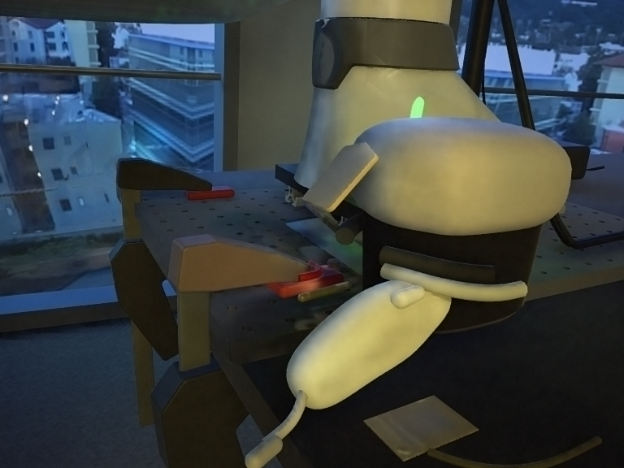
distance camera point (x=496, y=175)
Report lengths in millimeters.
Answer:
248
Where along the depth axis is point (x=50, y=393), counting from the camera (millimeters)?
Answer:
1638
Tell me if point (x=179, y=340) is nearer to the camera than 200mm.
Answer:
no
What's the distance from my viewpoint to point (x=374, y=430) (millimeters)?
Answer:
228
Determine whether point (x=427, y=352) or point (x=532, y=281) is closer to the camera.
Answer:
point (x=427, y=352)
If you measured straight from point (x=532, y=281) to point (x=374, y=430) with a ruler, what would you get (millimeters)?
Answer:
196
